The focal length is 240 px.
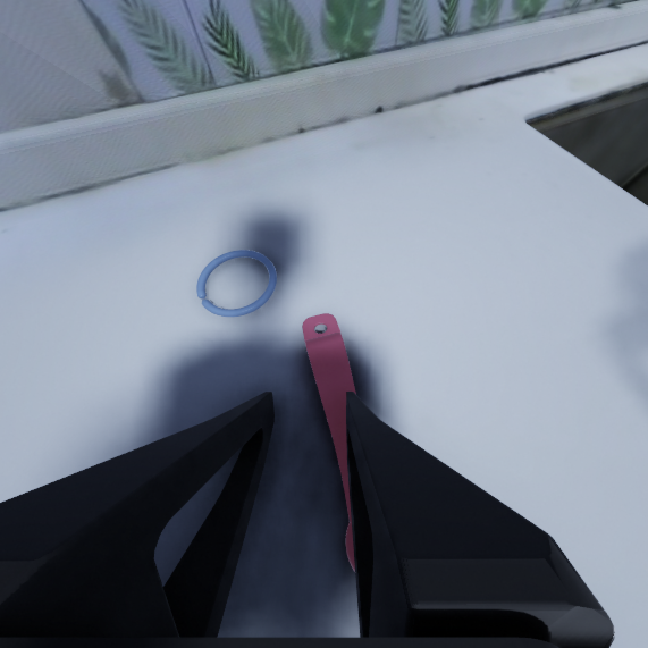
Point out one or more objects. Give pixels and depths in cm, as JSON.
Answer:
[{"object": "blue plastic ring", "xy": [255, 306], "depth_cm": 13.1}]

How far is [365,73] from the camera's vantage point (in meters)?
0.18

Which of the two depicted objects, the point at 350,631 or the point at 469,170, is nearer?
the point at 350,631

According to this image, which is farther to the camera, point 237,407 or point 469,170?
point 469,170

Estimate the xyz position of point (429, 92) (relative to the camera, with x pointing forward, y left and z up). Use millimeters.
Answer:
(208, -102, 219)

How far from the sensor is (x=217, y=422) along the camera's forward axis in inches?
2.61

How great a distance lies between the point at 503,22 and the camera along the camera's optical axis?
0.19m

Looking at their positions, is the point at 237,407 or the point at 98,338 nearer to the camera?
the point at 237,407

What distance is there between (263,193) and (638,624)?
26.4 cm

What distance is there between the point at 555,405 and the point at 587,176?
18.6 cm

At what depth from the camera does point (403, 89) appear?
0.20 meters

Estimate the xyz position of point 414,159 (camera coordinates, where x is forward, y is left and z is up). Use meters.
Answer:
(0.179, -0.075, 0.131)

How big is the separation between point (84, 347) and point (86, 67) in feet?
0.55

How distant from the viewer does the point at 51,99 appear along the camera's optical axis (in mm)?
153

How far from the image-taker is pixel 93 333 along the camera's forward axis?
0.14 meters

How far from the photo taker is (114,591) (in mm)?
36

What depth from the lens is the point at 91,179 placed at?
181 millimetres

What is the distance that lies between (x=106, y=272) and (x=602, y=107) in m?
0.45
